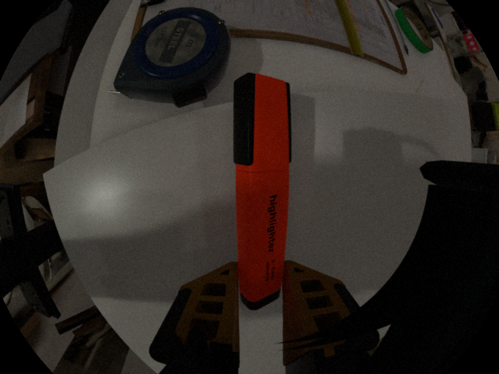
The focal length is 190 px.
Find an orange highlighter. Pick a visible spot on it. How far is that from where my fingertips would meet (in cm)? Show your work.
Where the fingertips would meet: pixel (260, 264), depth ~ 10.3 cm
Orange highlighter: pixel (260, 161), depth ~ 7.6 cm
Ahead = object depth - fingertip depth = 7.6 - 10.3 = -2.7 cm
Right of the fingertips ~ -0.2 cm
Down from the fingertips ~ -5.6 cm
Straight-line distance = sqrt(ahead**2 + right**2 + down**2) = sqrt((-2.7)**2 + (-0.2)**2 + (-5.6)**2) = 6.2 cm
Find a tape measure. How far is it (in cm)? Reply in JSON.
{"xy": [193, 64], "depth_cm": 8.8}
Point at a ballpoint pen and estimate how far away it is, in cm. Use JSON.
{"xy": [404, 45], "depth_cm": 14.2}
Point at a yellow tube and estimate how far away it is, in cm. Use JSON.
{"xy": [342, 7], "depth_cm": 12.2}
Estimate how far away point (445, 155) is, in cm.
16.0
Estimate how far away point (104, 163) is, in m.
0.11
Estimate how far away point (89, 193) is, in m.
0.11
